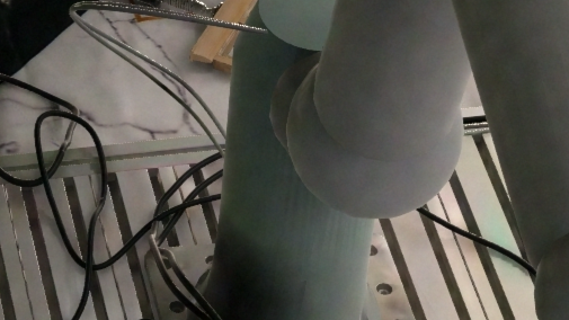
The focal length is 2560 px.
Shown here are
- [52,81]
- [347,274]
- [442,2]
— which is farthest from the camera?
[52,81]

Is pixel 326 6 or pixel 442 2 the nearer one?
pixel 442 2

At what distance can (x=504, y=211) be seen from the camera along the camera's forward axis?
2421mm

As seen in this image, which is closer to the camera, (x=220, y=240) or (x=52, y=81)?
(x=220, y=240)

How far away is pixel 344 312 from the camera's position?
7.113ft

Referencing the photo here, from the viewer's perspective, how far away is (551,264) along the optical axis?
1.434 m

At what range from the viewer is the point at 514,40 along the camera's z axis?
1500mm

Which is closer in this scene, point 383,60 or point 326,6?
point 383,60

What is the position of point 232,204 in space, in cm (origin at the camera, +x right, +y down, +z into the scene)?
(-4.2, 3.6, 210.1)

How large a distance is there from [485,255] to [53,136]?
1.495 feet

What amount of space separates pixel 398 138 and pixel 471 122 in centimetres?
63.0

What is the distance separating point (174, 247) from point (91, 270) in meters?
0.082

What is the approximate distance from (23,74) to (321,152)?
0.746 meters

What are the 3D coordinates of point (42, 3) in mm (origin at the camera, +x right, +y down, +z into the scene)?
(-253, -163, 2678)

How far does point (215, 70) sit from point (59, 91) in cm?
16.4

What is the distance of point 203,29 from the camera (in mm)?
2668

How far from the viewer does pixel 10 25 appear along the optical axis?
265.0cm

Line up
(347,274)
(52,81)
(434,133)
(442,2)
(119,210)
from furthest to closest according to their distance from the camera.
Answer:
(52,81)
(119,210)
(347,274)
(434,133)
(442,2)

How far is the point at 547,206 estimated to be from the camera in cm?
144.8

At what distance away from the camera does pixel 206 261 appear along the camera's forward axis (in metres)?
2.318

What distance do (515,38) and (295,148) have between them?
46.1 cm

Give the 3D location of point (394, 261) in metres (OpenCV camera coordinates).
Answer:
(0.102, 0.094, 2.361)

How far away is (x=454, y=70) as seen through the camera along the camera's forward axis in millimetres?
1811
